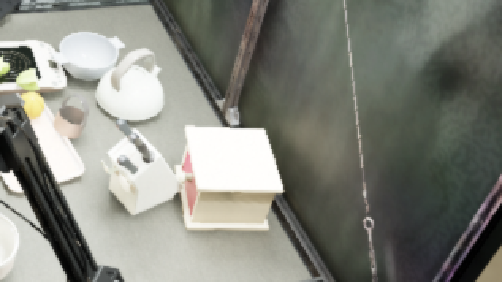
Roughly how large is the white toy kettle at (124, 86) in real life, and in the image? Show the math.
Real size ≈ 12.7 cm
Edge pixels: (96, 91), (159, 81)
Apparent size = √((159 - 96)² + (91 - 81)²) = 64 px
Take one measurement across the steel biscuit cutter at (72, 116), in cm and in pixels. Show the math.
Real size ≈ 8.5 cm
Edge pixels: (64, 136), (81, 95)
Apparent size = √((81 - 64)² + (136 - 95)²) = 44 px
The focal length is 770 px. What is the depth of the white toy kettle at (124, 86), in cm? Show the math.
Distance = focal length · real size / apparent size = 770 · 12.7 / 64 = 152.8 cm
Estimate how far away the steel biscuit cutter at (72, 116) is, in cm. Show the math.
Distance = focal length · real size / apparent size = 770 · 8.5 / 44 = 148.8 cm
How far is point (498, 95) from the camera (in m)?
0.927
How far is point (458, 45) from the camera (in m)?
0.978
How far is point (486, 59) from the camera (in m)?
0.937
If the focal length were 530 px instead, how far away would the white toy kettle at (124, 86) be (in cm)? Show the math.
Distance = focal length · real size / apparent size = 530 · 12.7 / 64 = 105.2 cm
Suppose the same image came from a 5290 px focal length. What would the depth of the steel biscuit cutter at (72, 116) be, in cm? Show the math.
Distance = focal length · real size / apparent size = 5290 · 8.5 / 44 = 1021.9 cm
